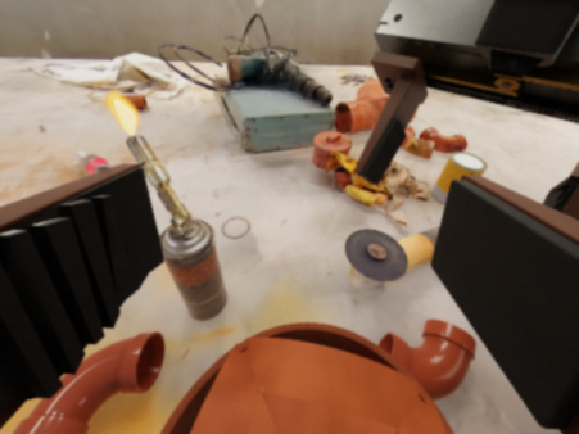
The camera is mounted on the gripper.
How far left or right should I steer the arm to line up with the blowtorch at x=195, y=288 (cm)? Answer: Estimate: 15.2 cm left.
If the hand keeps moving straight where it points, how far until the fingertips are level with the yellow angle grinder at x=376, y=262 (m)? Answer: It's 0.278 m.
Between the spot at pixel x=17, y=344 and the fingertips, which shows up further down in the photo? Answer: In the photo, the spot at pixel x=17, y=344 appears further down.
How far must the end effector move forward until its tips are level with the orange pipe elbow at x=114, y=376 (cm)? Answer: 13.8 cm forward.
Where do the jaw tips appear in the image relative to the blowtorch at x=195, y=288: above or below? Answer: The jaw tips appear above the blowtorch at x=195, y=288 in the image.
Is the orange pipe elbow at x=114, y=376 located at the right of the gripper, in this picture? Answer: no
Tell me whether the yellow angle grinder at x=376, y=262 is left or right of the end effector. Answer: Right!
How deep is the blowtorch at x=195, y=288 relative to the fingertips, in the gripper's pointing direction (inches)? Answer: 8.3 in in the pointing direction.
